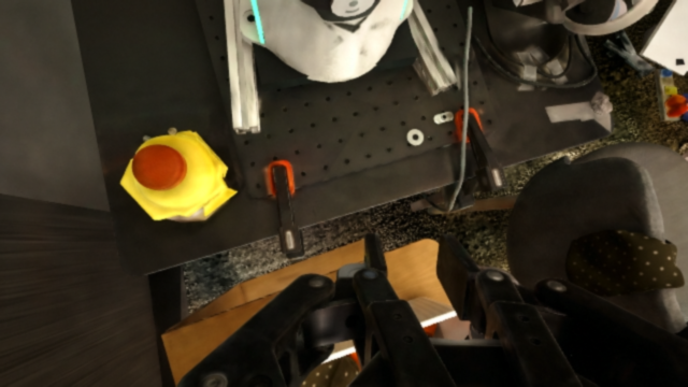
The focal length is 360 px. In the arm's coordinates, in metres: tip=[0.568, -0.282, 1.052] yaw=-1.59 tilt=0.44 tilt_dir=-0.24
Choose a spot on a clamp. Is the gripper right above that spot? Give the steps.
Clamp: at (287, 220)
Spot straight below the gripper: (318, 243)
Offset right in the picture ≈ -0.066 m
Offset up in the picture ≈ 0.025 m
Picture right, in the arm's axes = (cos(yaw), sin(yaw)) = (cos(-1.59), sin(-1.59)) = (-0.019, -1.000)
Picture up, in the arm's axes = (-sin(yaw), cos(yaw)) = (1.000, -0.019)
Move = offset right × picture right + offset up × picture up = -0.066 × (-0.019, -1.000) + 0.025 × (1.000, -0.019) = (0.026, 0.066) m
Target = tip + move = (0.568, -0.282) + (0.026, 0.066) = (0.594, -0.216) m
Length of the move = √(0.026² + 0.066²) = 0.071 m
Lined up (within 0.02 m)? 0.071 ≥ 0.02, so no
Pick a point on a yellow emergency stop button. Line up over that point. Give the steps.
Yellow emergency stop button: at (187, 175)
Spot straight below the gripper: (318, 243)
Offset right in the picture ≈ -0.157 m
Offset up in the picture ≈ 0.062 m
Picture right, in the arm's axes = (cos(yaw), sin(yaw)) = (cos(-1.59), sin(-1.59)) = (-0.019, -1.000)
Picture up, in the arm's axes = (-sin(yaw), cos(yaw)) = (1.000, -0.019)
Move = offset right × picture right + offset up × picture up = -0.157 × (-0.019, -1.000) + 0.062 × (1.000, -0.019) = (0.065, 0.156) m
Target = tip + move = (0.568, -0.282) + (0.065, 0.156) = (0.633, -0.126) m
Length of the move = √(0.065² + 0.156²) = 0.169 m
Lined up to begin with (within 0.02 m)? 0.169 ≥ 0.02, so no
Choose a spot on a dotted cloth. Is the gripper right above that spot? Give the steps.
Dotted cloth: at (645, 262)
Spot straight below the gripper: (318, 243)
Offset right in the picture ≈ 0.376 m
Offset up in the picture ≈ -0.014 m
Picture right, in the arm's axes = (cos(yaw), sin(yaw)) = (cos(-1.59), sin(-1.59)) = (-0.019, -1.000)
Picture up, in the arm's axes = (-sin(yaw), cos(yaw)) = (1.000, -0.019)
Move = offset right × picture right + offset up × picture up = 0.376 × (-0.019, -1.000) + (-0.014) × (1.000, -0.019) = (-0.021, -0.376) m
Target = tip + move = (0.568, -0.282) + (-0.021, -0.376) = (0.547, -0.658) m
Length of the move = √((-0.021)² + (-0.376)²) = 0.377 m
Lined up (within 0.02 m)? 0.377 ≥ 0.02, so no
